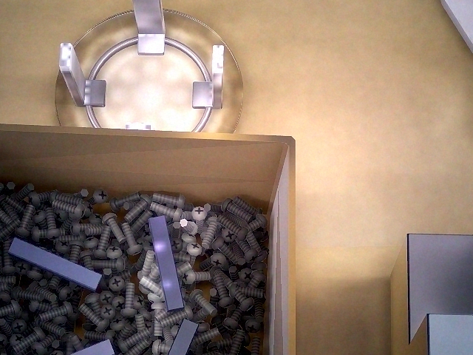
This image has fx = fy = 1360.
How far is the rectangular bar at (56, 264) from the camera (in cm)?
73.0
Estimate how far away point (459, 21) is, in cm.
78.5
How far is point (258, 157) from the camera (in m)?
0.684
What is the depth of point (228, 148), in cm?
67.6
